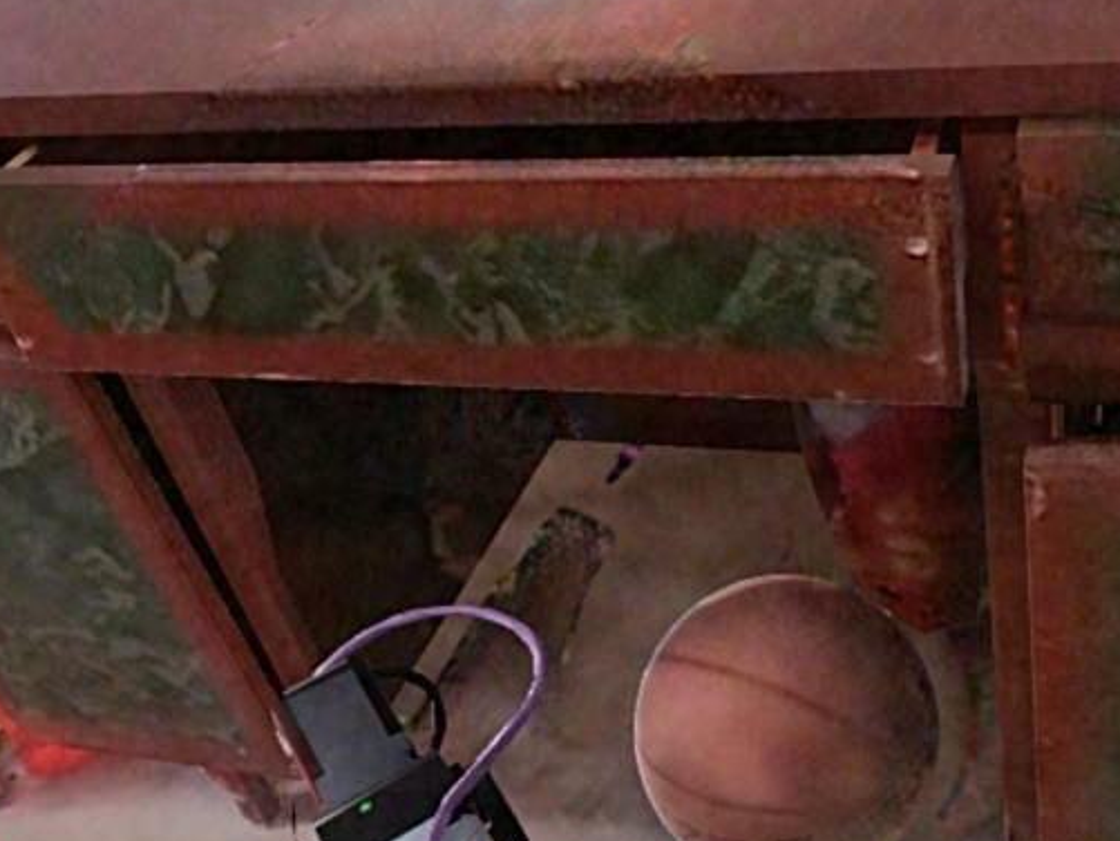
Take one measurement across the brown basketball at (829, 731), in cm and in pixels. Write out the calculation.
Actual span ≈ 22.2 cm
Edge pixels: (635, 731), (938, 731)
Span in pixels = 938 - 635 = 303 px
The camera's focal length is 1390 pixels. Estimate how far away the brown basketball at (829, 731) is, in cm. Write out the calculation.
Distance = focal length · actual span / span in pixels = 1390 · 22.2 / 303 = 101.8 cm
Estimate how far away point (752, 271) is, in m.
0.60
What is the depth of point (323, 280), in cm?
66.5
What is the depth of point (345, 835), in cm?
64.6
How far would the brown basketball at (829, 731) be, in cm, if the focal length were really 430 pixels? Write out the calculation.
Distance = focal length · actual span / span in pixels = 430 · 22.2 / 303 = 31.5 cm
